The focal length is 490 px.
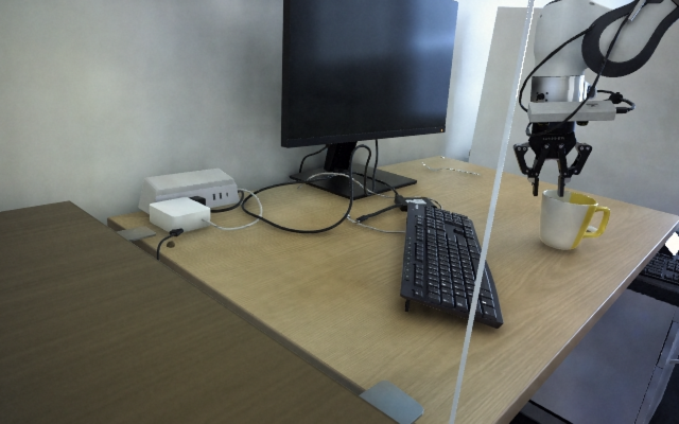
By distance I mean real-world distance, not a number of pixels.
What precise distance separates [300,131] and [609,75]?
563 millimetres

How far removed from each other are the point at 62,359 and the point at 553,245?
2.786 ft

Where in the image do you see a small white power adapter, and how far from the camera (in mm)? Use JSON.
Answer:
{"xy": [177, 217], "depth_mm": 846}

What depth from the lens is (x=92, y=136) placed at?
2.860 ft

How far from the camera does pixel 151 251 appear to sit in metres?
0.80

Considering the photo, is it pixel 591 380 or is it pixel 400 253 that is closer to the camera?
pixel 400 253

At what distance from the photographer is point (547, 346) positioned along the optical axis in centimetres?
63.2

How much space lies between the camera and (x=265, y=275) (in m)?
0.74

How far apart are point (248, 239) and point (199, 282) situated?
0.17 meters

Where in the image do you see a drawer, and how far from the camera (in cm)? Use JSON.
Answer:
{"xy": [668, 349], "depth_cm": 132.7}

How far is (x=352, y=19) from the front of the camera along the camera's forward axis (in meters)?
1.05

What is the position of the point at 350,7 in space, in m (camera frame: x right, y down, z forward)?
(0.024, -0.434, 1.040)

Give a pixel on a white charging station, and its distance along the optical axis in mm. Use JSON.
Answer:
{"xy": [214, 193], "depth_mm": 1000}

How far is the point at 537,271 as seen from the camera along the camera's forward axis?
0.85 metres

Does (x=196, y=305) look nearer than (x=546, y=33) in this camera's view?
Yes

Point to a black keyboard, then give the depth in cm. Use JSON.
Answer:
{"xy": [425, 271], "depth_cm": 74.5}

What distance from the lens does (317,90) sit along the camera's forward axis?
1.02 meters

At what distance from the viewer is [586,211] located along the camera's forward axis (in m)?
0.92

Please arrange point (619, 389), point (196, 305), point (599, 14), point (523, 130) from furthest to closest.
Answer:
1. point (523, 130)
2. point (619, 389)
3. point (599, 14)
4. point (196, 305)

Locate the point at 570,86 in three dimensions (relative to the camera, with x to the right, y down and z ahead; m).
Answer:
(0.405, -0.220, 0.857)

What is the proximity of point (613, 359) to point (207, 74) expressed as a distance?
1359mm
